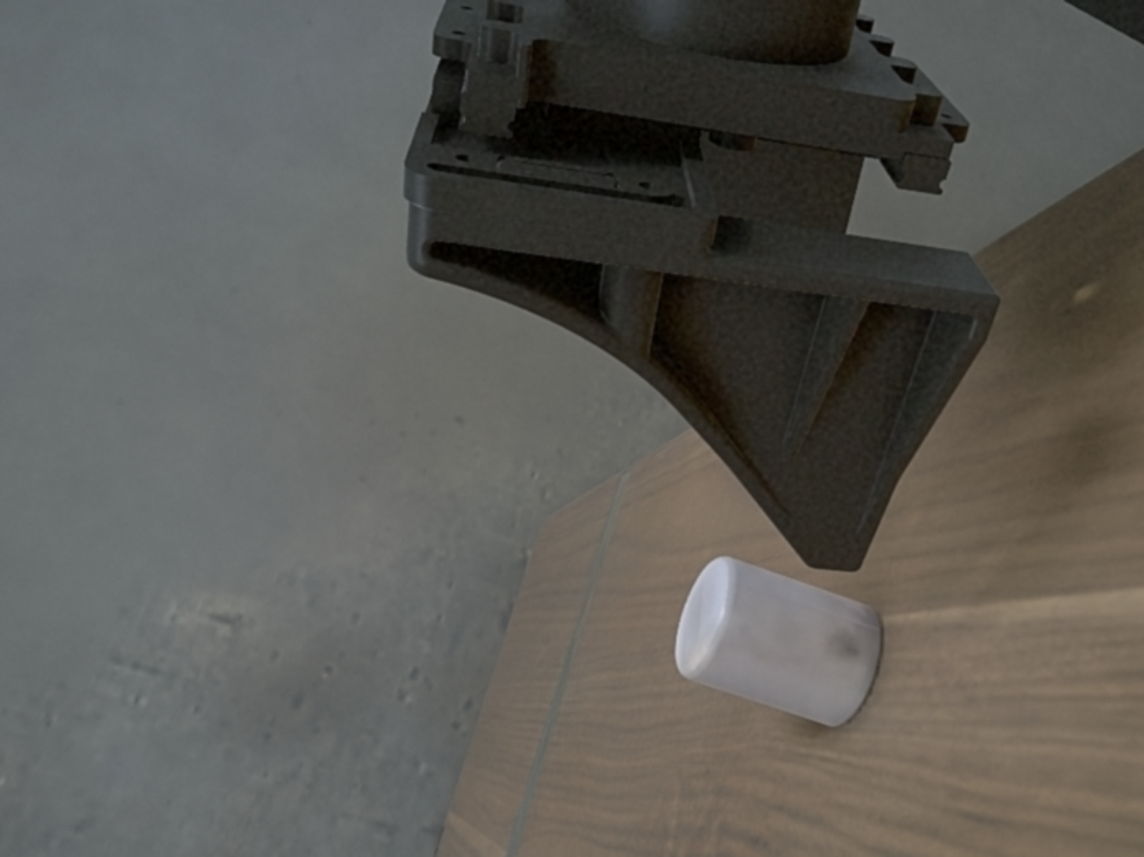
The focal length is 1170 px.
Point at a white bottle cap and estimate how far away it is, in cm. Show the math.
Location: (768, 657)
Edges: (683, 609), (875, 673)
Apparent size = √((875 − 683)² + (673 − 609)²) = 202 px
True size ≈ 5.3 cm
Depth = focal length × true size / apparent size = 1170 × 5.3 / 202 = 30.7 cm
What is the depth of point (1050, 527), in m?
0.249
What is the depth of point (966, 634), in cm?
26.5
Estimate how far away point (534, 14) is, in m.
0.207
